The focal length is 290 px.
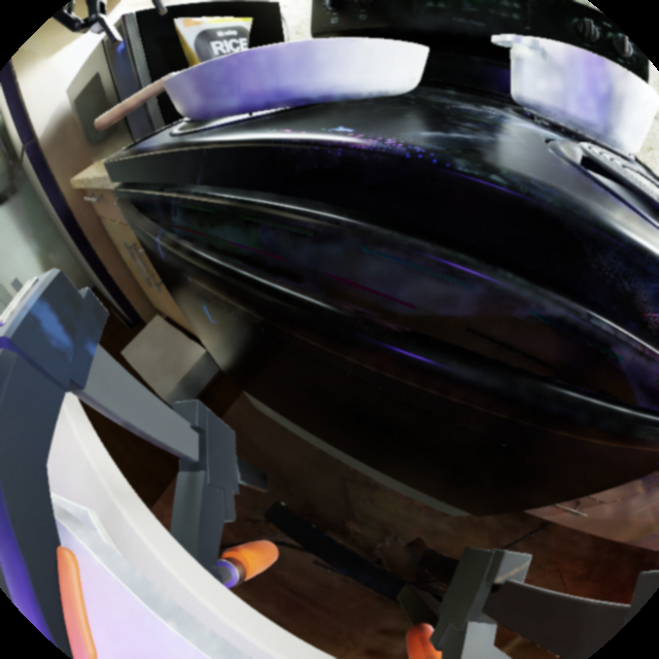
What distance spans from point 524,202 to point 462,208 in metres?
0.030

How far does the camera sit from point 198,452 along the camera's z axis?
128 mm

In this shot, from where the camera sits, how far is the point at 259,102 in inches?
6.60

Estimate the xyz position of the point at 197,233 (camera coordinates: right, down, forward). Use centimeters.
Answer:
(-13.7, -10.0, 26.6)

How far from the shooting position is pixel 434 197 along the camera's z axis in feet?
0.399

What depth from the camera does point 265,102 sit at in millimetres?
168

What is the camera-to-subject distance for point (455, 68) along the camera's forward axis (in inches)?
15.54

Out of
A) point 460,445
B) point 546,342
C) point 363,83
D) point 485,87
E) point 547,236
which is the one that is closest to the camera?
point 547,236

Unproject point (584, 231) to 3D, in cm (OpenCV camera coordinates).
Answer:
(11.0, -4.2, 8.5)

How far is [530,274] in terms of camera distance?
0.128m

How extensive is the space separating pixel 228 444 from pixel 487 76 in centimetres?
74.7

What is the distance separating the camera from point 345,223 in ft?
0.544

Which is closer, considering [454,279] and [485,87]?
[454,279]

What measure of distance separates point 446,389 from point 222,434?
126mm

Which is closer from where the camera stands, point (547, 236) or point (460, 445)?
point (547, 236)

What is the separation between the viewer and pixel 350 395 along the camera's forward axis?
0.348m

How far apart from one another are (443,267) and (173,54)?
2.274 ft
